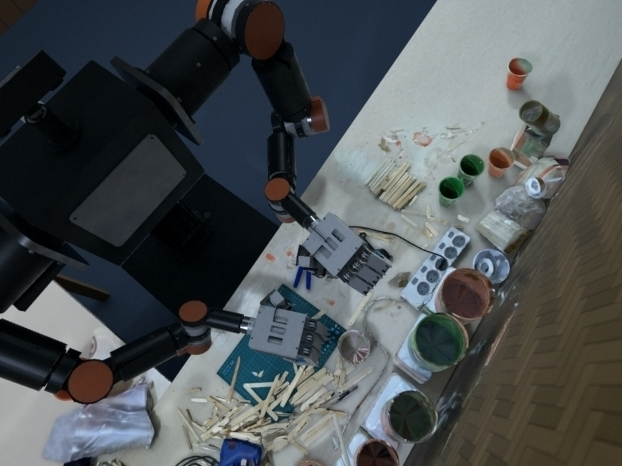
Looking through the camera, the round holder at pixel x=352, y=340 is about 1.12 m away.
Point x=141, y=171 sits 0.86 m from the camera.
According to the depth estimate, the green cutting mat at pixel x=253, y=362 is 1.14 m from the camera.
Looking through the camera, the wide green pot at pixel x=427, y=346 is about 0.91 m away.
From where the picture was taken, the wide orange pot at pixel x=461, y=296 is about 0.95 m away.
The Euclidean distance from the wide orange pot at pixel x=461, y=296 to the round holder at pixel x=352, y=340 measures 0.32 m.
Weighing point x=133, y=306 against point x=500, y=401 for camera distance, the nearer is point x=500, y=401.
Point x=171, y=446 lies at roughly 1.09 m from the camera.
